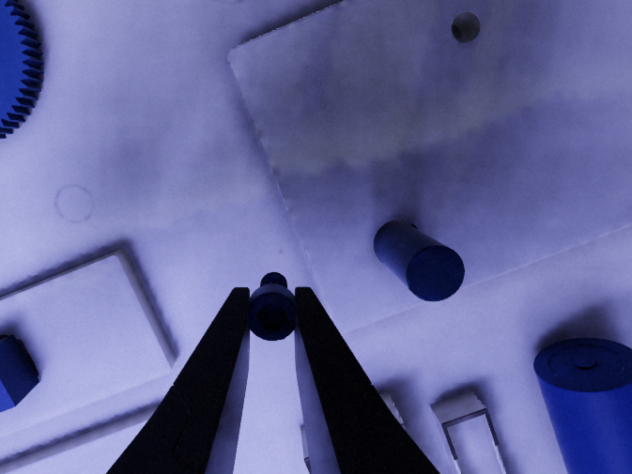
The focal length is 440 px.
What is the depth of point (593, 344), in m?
0.17
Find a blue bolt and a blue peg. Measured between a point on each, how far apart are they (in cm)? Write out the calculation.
Blue bolt: pixel (263, 302), depth: about 10.7 cm
Blue peg: pixel (404, 248), depth: about 12.7 cm
Gap across the image: about 4.2 cm
Depth gap = 12.7 - 10.7 = 2.0 cm
Total distance = sqrt(gap across the image^2 + depth gap^2) = sqrt(4.2^2 + 2.0^2) = 4.7 cm
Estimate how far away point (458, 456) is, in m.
0.18
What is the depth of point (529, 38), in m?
0.14
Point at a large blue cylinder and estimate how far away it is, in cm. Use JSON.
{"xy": [594, 400], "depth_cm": 14.6}
